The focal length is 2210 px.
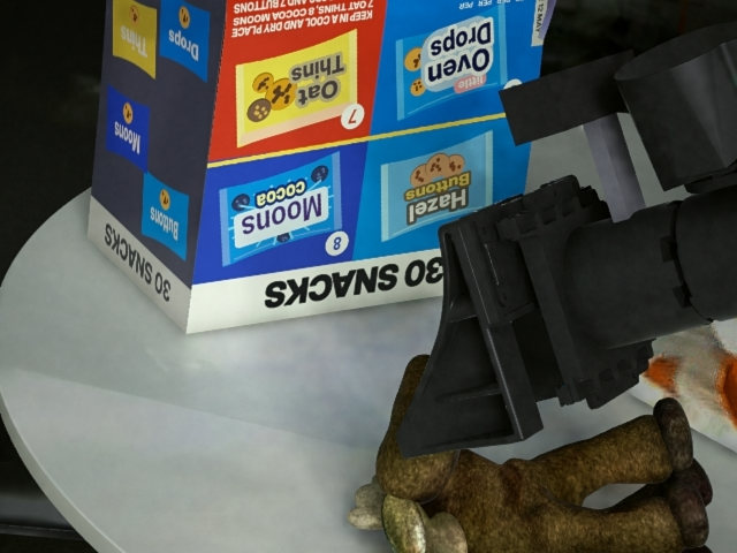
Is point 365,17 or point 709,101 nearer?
point 709,101

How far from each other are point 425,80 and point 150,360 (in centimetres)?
23.6

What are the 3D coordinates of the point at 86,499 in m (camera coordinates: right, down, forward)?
(-0.143, 0.113, 1.122)

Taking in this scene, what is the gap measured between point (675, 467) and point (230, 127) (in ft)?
1.111

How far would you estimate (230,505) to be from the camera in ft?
3.722

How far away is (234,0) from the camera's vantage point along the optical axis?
1220mm

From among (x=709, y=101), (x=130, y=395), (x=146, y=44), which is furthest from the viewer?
(x=146, y=44)

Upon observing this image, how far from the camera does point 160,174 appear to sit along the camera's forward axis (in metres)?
1.317

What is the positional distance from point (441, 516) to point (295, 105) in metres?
0.319

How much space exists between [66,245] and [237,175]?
0.592 feet

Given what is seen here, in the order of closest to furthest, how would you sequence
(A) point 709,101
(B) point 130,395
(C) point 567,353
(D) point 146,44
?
(A) point 709,101 → (C) point 567,353 → (B) point 130,395 → (D) point 146,44

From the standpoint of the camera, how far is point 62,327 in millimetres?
1299

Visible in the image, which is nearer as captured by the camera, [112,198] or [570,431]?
[570,431]

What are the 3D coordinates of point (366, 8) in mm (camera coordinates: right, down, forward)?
(-1, -154, 1276)

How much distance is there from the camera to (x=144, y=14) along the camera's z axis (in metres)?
1.315

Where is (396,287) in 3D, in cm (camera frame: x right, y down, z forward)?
(1.8, 0.7, 138.2)

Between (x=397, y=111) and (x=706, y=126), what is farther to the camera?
(x=397, y=111)

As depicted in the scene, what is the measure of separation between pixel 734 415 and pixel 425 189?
243 mm

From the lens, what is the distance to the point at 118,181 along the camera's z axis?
137.2 centimetres

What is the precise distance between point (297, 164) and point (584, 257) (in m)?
0.356

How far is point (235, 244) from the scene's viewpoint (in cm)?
129.8

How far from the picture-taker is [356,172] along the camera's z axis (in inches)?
52.16

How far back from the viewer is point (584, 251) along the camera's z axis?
0.974 meters
